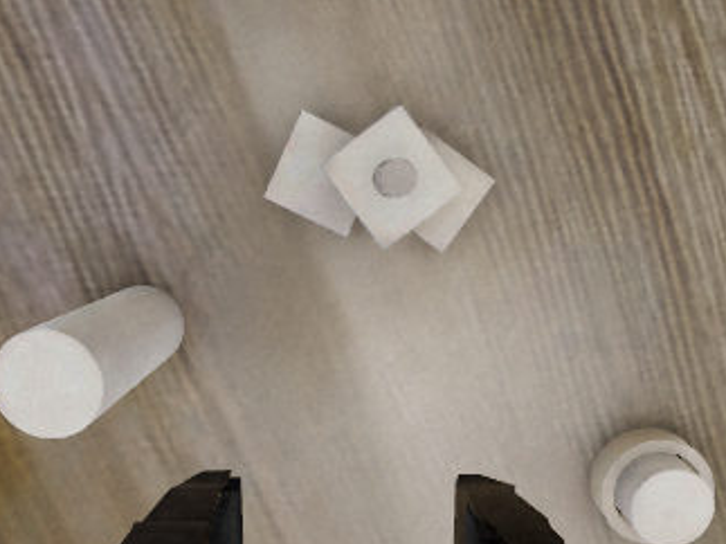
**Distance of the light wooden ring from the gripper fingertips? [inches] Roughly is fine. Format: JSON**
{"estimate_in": 6}

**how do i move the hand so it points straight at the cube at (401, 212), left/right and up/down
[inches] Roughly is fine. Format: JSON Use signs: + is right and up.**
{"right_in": 1, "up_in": 3}

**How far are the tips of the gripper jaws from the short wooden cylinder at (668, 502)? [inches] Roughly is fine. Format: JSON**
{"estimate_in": 5}

